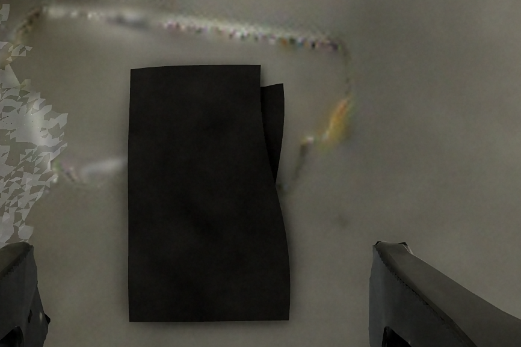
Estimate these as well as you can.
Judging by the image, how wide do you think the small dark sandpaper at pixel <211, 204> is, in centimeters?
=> 3.4 cm
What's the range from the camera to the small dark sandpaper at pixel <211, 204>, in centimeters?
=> 16.7 cm
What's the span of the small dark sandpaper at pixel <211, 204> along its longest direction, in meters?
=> 0.060 m
